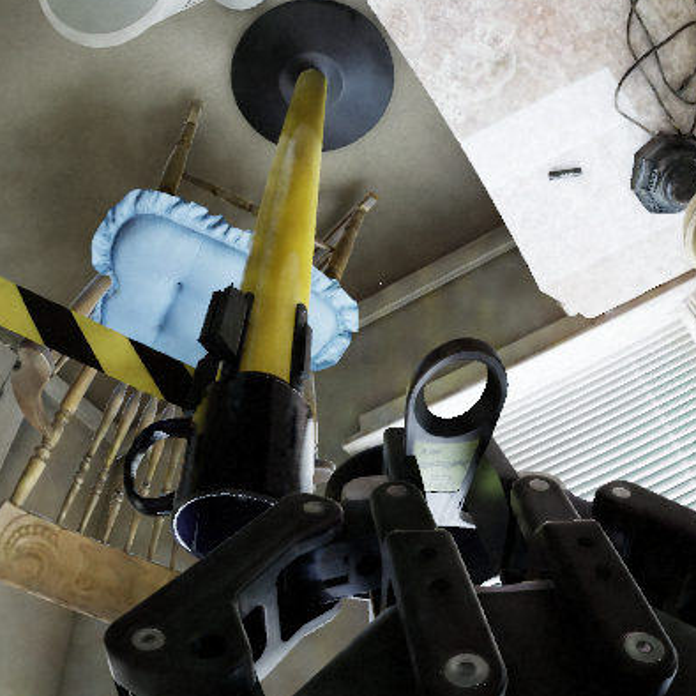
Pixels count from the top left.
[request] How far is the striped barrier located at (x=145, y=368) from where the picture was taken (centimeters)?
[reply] 42.9 cm
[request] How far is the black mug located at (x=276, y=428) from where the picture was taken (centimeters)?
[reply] 33.8 cm
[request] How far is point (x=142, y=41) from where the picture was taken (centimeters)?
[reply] 111.0 cm
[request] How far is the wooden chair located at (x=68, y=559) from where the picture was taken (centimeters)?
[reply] 93.5 cm
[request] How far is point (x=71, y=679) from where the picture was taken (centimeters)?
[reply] 119.7 cm
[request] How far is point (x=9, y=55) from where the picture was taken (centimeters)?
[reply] 108.7 cm
